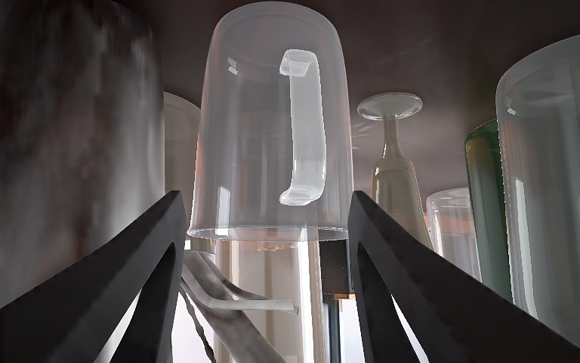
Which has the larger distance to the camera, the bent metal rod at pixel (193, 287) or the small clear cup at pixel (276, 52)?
When the bent metal rod at pixel (193, 287) and the small clear cup at pixel (276, 52) are compared by camera distance, the farther is the bent metal rod.
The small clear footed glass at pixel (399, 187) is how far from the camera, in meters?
The distance between the lens and the small clear footed glass at pixel (399, 187) is 0.236 m.
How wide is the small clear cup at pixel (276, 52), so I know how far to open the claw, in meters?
The true width of the small clear cup at pixel (276, 52) is 0.060 m.
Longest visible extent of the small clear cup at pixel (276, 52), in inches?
A ruler laid along the small clear cup at pixel (276, 52) would read about 4.3 in.
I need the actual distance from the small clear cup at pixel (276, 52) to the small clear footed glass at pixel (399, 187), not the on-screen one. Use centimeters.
The straight-line distance between the small clear cup at pixel (276, 52) and the small clear footed glass at pixel (399, 187) is 12.3 cm.
